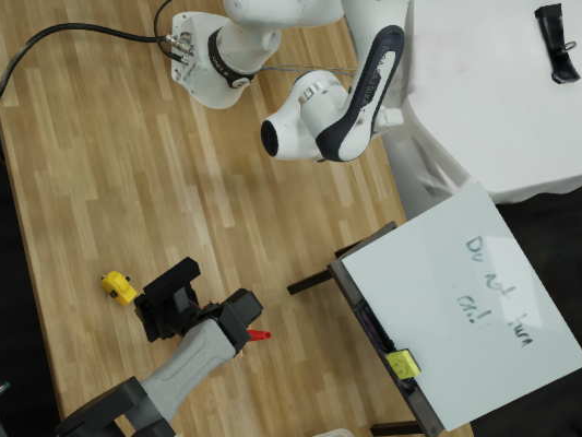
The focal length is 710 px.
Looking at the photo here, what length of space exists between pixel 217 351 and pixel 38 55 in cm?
75.5

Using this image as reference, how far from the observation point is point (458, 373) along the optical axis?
1359 mm

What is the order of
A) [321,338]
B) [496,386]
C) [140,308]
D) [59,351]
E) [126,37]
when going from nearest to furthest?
[140,308], [59,351], [496,386], [126,37], [321,338]

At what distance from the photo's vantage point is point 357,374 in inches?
61.30

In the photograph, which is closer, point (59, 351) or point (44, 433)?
point (59, 351)

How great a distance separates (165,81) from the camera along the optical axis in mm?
1522

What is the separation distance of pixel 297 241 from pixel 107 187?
0.436 meters

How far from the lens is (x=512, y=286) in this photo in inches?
51.64

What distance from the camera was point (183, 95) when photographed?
60.47 inches

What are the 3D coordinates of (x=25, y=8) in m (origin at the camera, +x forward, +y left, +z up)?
(1.406, 0.527, 0.418)

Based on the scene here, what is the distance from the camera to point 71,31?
56.79 inches

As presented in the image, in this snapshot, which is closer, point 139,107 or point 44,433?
point 139,107

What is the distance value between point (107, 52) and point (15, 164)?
0.321 metres

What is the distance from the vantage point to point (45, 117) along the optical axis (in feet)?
4.464

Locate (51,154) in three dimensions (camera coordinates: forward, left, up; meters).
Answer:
(1.346, 0.455, 0.122)

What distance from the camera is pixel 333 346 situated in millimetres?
1545

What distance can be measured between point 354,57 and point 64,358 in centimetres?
105.3
